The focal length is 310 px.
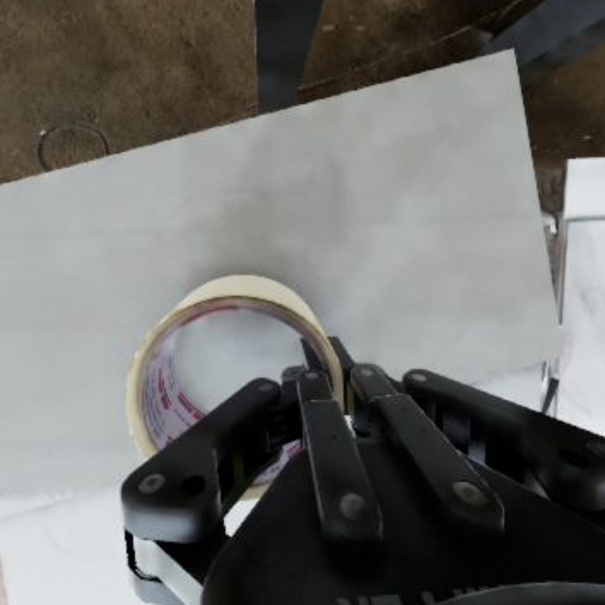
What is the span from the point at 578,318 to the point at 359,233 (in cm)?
55.2

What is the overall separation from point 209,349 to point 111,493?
0.421ft

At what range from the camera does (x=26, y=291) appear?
170mm

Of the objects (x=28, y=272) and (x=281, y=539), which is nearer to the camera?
(x=281, y=539)

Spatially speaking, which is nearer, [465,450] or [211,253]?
[465,450]

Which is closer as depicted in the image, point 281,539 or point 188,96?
point 281,539

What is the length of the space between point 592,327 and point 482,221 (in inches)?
20.32

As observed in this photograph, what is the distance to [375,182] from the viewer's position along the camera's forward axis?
0.184 metres

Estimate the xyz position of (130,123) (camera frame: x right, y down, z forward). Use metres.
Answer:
(-0.754, -0.782, 1.134)

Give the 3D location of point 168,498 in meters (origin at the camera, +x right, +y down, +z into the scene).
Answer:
(-0.031, 0.042, 0.074)

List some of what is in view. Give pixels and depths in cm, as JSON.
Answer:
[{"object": "long white tile", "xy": [593, 199], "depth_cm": 51.3}, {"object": "pale yellow tape roll", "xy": [147, 393], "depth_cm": 13.4}]

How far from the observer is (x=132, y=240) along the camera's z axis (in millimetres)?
172

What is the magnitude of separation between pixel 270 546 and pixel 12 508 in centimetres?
24.7

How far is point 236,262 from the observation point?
18.5cm

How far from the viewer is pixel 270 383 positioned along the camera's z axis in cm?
12.0

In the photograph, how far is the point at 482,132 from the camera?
186mm

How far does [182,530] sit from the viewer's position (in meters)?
0.073

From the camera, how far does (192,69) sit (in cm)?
109.6
